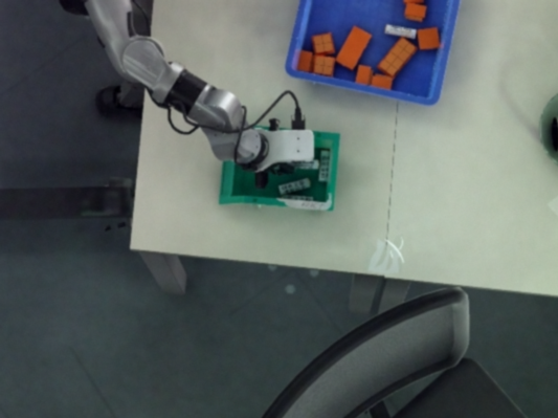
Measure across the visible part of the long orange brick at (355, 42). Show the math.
Real span ≈ 6.5 cm
Edges: (343, 65), (363, 30)
Span in the image = sqrt((363 - 343)^2 + (65 - 30)^2) = 40 px
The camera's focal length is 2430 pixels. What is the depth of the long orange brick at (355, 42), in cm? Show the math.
Distance from the camera = focal length * real span / span in the image = 2430 * 6.5 / 40 = 394.9 cm
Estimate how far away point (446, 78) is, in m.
3.879
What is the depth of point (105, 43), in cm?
363.3
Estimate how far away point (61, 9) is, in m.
4.673
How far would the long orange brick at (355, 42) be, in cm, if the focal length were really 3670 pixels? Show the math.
Distance from the camera = focal length * real span / span in the image = 3670 * 6.5 / 40 = 596.4 cm
